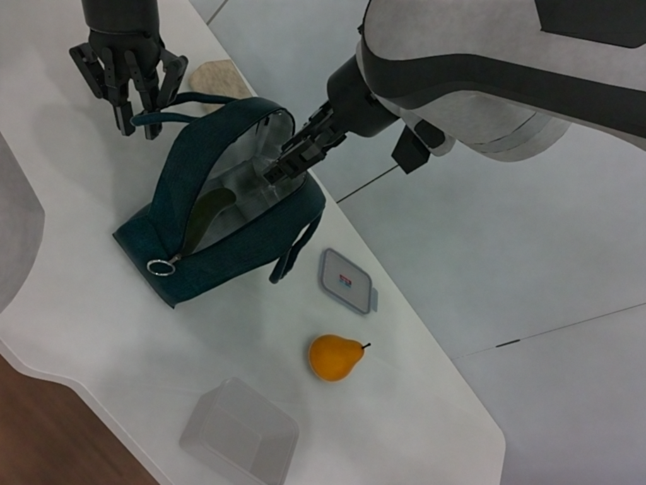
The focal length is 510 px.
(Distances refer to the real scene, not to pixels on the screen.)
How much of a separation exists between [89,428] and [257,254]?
34.79 inches

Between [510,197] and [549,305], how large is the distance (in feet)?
0.707

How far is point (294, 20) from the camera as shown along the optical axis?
83.4 centimetres

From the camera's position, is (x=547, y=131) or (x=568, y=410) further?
(x=568, y=410)

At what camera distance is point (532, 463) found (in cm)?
109.2

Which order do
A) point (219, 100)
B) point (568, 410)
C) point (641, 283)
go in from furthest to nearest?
point (568, 410)
point (641, 283)
point (219, 100)

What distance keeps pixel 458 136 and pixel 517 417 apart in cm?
86.2

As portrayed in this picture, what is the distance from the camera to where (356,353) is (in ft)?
2.370

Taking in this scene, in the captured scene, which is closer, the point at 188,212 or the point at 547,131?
the point at 547,131

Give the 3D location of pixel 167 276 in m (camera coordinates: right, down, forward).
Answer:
(-0.176, 0.039, 0.574)

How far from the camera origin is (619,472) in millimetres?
1005

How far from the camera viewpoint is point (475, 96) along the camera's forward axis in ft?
1.024

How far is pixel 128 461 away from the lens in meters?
1.196

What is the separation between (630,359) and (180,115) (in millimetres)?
834

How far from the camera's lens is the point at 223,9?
87.7 centimetres

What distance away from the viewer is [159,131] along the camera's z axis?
60.9 centimetres

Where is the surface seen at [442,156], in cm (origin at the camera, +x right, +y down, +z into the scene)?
(19.9, -14.2, 84.2)
